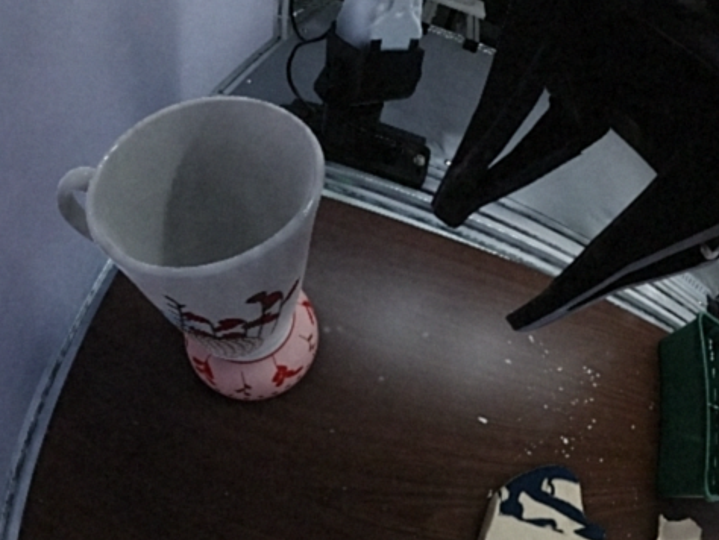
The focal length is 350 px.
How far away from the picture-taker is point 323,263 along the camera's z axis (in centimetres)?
32.8

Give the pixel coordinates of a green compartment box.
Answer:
(693,437)

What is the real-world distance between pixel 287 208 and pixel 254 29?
474mm

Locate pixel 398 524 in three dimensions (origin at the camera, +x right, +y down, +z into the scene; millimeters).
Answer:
(34, 199, 229)

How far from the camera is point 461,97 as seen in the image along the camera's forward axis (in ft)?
1.71

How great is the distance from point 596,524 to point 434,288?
30.8 centimetres

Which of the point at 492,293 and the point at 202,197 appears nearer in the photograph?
the point at 202,197

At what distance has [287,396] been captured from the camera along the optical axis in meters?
0.26

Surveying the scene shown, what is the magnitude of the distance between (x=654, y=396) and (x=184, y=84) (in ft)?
2.35

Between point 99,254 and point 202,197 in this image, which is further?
point 99,254

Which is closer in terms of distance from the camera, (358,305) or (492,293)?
(358,305)

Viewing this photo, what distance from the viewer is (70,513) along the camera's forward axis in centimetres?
17.1

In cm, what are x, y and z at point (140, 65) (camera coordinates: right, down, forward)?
(-21.8, -21.5, 27.3)

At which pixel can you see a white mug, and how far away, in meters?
(182, 172), 0.158 meters

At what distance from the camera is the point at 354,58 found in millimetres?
260

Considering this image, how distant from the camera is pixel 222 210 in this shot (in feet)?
0.64

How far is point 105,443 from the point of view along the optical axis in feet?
0.69

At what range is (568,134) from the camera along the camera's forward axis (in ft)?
0.34

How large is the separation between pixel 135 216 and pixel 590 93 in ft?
0.61
